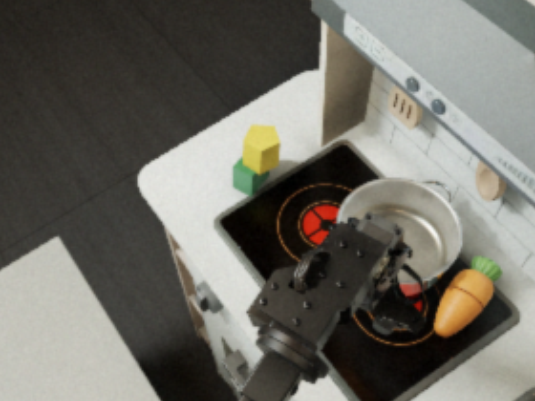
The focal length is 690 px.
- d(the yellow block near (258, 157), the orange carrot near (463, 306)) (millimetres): 252
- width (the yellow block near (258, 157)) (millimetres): 40
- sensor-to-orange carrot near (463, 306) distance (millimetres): 663
